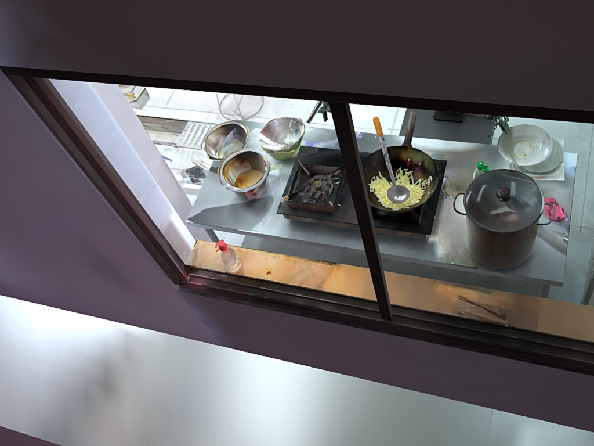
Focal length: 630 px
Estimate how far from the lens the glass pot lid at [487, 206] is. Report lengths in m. 2.54
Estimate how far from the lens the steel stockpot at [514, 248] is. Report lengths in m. 2.61
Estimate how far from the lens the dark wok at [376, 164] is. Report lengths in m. 2.93
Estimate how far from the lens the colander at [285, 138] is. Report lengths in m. 3.37
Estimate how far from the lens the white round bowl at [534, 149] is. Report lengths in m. 2.97
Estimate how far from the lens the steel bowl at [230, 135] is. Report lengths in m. 3.49
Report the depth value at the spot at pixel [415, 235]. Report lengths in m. 2.88
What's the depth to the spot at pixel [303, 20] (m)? 1.37
